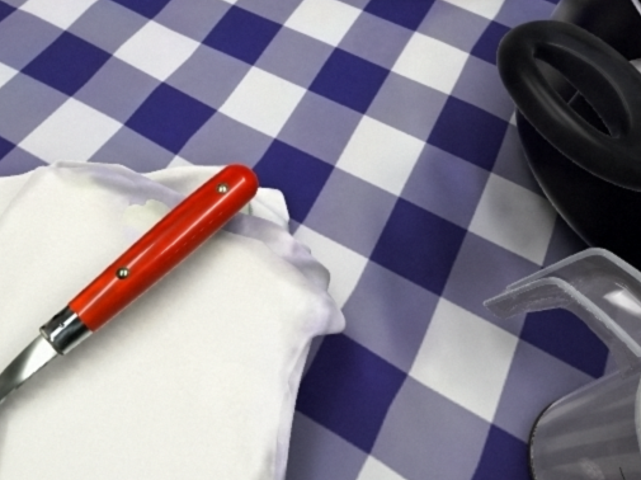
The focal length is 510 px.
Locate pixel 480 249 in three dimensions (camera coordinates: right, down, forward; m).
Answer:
(0.083, 0.005, 0.282)

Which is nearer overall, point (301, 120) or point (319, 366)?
point (319, 366)

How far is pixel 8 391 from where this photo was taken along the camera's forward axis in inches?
6.46

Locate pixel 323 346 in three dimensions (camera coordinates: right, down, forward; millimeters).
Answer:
(0, 50, 245)

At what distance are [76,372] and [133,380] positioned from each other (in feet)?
0.072

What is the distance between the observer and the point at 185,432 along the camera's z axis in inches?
7.27

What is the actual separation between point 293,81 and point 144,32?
0.357 ft

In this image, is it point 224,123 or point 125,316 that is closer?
point 125,316

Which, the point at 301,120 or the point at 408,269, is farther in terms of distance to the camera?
the point at 301,120

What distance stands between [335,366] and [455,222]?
106 millimetres

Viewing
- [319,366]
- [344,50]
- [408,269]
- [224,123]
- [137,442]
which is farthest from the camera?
[344,50]

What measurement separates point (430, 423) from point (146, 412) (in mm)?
126

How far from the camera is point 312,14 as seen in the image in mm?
352

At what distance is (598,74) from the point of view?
0.633ft

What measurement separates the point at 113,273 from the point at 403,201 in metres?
0.167

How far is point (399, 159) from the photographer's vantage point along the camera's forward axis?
0.303 m

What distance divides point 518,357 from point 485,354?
1.6cm

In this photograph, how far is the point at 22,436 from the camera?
0.555 feet

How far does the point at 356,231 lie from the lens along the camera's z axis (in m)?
0.276

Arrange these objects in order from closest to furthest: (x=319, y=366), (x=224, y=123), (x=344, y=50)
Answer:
(x=319, y=366) → (x=224, y=123) → (x=344, y=50)

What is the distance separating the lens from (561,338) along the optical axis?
265 millimetres

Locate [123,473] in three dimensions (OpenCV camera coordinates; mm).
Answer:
(-70, 83, 175)

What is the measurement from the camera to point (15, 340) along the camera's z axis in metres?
0.183
